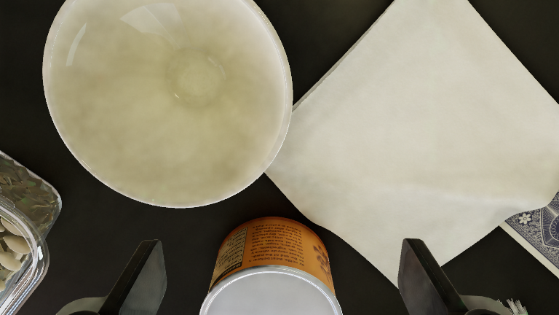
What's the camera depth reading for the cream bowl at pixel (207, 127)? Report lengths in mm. About 225 millimeters.
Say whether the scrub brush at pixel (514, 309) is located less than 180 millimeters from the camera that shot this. No.
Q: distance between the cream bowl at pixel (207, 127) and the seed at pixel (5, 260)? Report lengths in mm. About 142 millimeters.
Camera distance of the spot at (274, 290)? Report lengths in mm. About 215 millimeters.
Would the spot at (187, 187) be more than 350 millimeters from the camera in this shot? No.
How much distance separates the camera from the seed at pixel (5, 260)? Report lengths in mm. About 220 millimeters.
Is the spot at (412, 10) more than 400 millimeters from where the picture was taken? No.
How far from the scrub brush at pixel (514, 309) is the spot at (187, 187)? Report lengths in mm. About 262 millimeters.
